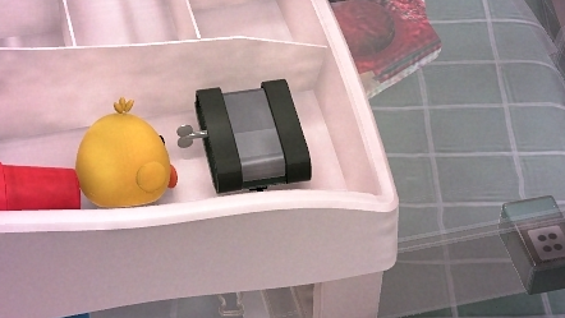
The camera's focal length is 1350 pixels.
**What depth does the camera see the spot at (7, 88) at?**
48.9 centimetres

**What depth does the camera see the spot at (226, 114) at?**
48.6 centimetres

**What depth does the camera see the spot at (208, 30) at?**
55.3 centimetres

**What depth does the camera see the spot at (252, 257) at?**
44.9 centimetres

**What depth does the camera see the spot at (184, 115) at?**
51.8 centimetres

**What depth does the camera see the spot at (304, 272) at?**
46.2 centimetres

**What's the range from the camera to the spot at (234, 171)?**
46.9 centimetres

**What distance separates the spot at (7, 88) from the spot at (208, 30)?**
9.8 centimetres

